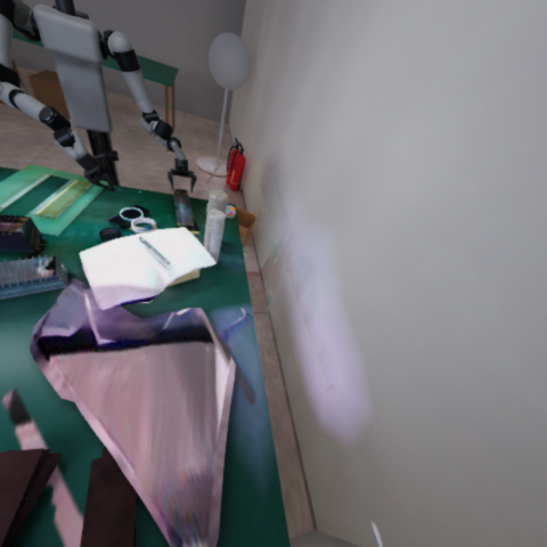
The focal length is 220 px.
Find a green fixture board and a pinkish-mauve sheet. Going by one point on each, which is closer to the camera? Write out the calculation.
Green fixture board: pixel (56, 209), depth ≈ 82.4 cm
Pinkish-mauve sheet: pixel (172, 374), depth ≈ 54.6 cm
Depths: 54.6 < 82.4
Closer: pinkish-mauve sheet
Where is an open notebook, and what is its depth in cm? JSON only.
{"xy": [135, 262], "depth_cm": 69.1}
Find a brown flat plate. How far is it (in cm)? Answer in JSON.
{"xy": [182, 217], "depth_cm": 99.1}
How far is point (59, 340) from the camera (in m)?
0.52
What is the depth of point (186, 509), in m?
0.41
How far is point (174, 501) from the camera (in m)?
0.41
